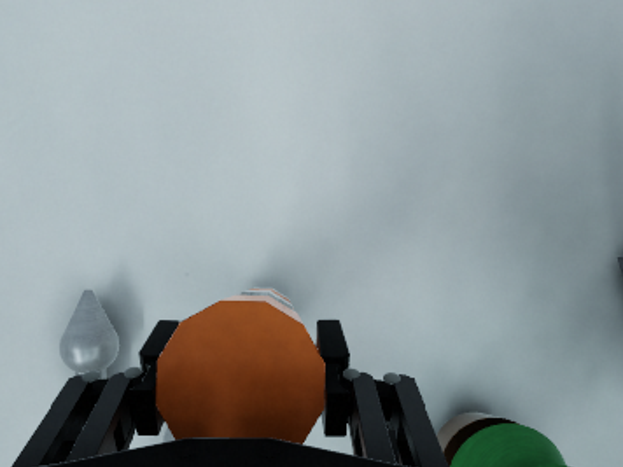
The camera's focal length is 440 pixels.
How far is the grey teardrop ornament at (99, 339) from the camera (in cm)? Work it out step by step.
Actual size ≈ 3.1 cm
Edge pixels: (68, 325), (118, 349)
Size in pixels = √((118 - 68)² + (349 - 325)²) = 55 px
Distance = focal length · actual size / size in pixels = 440 · 3.1 / 55 = 24.8 cm
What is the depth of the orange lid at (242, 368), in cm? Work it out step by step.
Actual size ≈ 4.2 cm
Edge pixels: (157, 366), (325, 371)
Size in pixels = √((325 - 157)² + (371 - 366)²) = 168 px
Distance = focal length · actual size / size in pixels = 440 · 4.2 / 168 = 11.0 cm
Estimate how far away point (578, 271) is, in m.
0.283
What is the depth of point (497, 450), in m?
0.224
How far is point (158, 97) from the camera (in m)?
0.281
